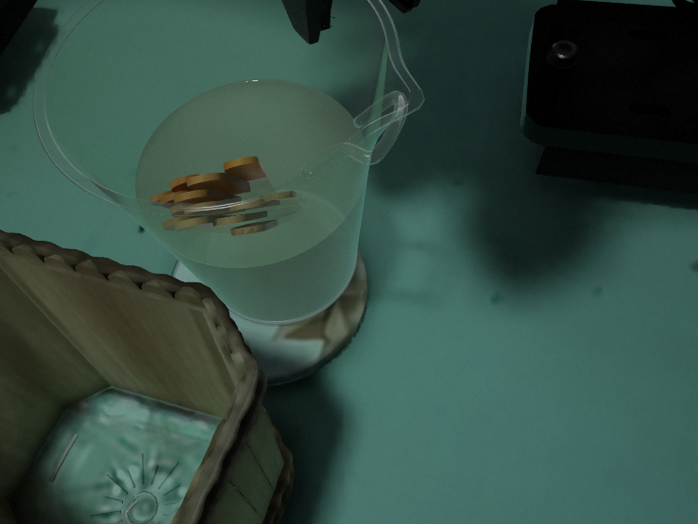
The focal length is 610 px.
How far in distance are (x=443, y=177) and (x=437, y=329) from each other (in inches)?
2.99

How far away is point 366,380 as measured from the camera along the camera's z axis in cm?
24.0

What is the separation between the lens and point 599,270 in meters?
0.258

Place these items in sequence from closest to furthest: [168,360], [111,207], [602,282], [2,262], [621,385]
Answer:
1. [2,262]
2. [168,360]
3. [621,385]
4. [602,282]
5. [111,207]

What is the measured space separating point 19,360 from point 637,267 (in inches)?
9.36

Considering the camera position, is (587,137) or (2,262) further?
(587,137)

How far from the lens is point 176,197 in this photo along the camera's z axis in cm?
15.6

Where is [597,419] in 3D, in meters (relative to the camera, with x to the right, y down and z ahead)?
(0.090, 0.057, 0.230)

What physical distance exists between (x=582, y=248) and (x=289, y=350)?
0.130m

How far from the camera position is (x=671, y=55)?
248mm

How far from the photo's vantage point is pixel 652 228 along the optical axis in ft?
0.874

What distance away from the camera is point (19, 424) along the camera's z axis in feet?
0.693

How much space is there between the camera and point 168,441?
0.227 meters

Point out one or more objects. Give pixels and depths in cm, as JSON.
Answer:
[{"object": "round coaster", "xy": [309, 338], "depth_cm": 24.3}]

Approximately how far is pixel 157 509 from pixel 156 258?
0.351 ft

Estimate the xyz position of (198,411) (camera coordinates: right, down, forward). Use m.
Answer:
(-0.058, 0.057, 0.232)

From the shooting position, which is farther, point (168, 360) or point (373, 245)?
point (373, 245)

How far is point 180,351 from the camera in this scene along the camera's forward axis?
180 millimetres
